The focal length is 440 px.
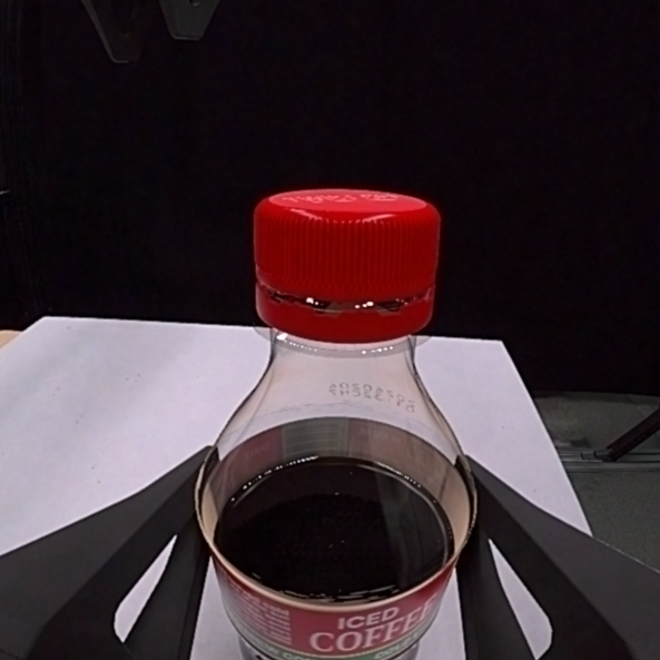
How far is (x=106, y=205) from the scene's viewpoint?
3.835 ft

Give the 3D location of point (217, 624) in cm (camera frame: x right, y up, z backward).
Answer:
(-4.7, -12.5, -15.5)

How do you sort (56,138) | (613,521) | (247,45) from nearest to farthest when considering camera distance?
(247,45), (613,521), (56,138)

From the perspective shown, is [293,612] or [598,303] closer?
[293,612]

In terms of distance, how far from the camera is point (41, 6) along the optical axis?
0.864 m

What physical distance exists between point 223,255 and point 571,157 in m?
1.027

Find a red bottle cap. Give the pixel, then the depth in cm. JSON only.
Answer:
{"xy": [365, 229], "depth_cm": 5.6}

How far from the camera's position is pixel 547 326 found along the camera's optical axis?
1.334 meters

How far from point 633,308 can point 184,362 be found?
1.489 meters

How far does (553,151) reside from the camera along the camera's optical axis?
3.618ft

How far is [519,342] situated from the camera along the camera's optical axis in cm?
136.8

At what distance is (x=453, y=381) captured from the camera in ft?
1.110

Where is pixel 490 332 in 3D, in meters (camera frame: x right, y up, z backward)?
(0.514, -0.005, -1.356)

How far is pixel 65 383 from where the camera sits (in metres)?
0.317

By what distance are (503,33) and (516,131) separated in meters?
0.286

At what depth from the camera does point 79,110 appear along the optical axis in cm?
103.9

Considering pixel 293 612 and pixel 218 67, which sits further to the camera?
pixel 218 67
